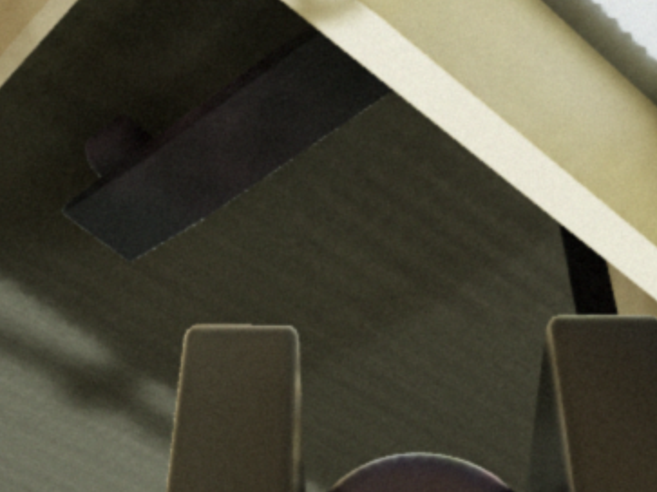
is the spot at <11, 407> more distant from the lens than the spot at <185, 94>
Reply YES or NO.
Answer:
YES.
Tell me how far it is between the spot at <428, 362> and the spot at <185, 94>. Answer in m. Round it.
Answer:
0.4 meters.
Let me know the depth of the spot at <125, 304>. Answer in m. Round it.
Answer:
1.3 meters.
What is the distance between the spot at <435, 284> and the spot at <125, 304>, measured point to point (m)? Round it.
Answer:
0.3 meters.
How far does the camera sit from the spot at <24, 413> (m)? Round it.
Answer:
1.4 meters.
